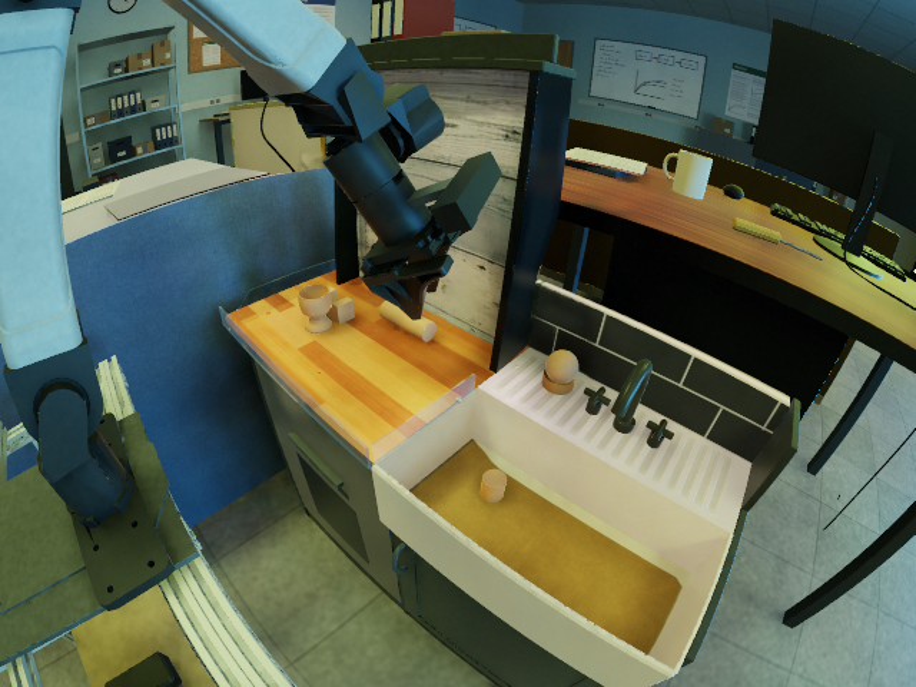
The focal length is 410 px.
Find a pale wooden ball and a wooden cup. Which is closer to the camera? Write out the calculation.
Pale wooden ball: pixel (563, 359), depth ≈ 47.4 cm
Wooden cup: pixel (317, 302), depth ≈ 54.0 cm
Compare the depths: 47.4 < 54.0
Closer to the camera: pale wooden ball
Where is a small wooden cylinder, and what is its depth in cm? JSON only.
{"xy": [488, 488], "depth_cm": 45.1}
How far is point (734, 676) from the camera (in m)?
0.543
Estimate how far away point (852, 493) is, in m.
0.902
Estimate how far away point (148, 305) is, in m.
0.539
